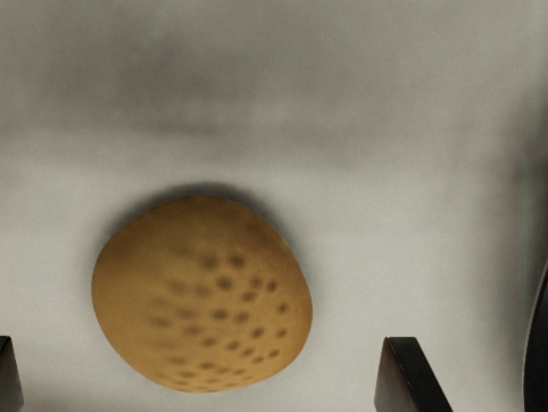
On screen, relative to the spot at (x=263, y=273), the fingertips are lower.
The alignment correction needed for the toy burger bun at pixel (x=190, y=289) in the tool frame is 0.1 in to the left and 0.2 in up.
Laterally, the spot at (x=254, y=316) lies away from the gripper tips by 0.6 in to the right.
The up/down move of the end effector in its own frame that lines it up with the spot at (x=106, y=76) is 2.3 in up.
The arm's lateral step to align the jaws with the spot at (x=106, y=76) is 1.0 in to the left.
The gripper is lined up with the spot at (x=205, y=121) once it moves 0.1 in to the right and 1.8 in up.
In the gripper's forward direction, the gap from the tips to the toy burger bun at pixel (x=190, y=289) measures 0.4 in.
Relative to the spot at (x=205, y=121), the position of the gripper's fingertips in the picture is lower.
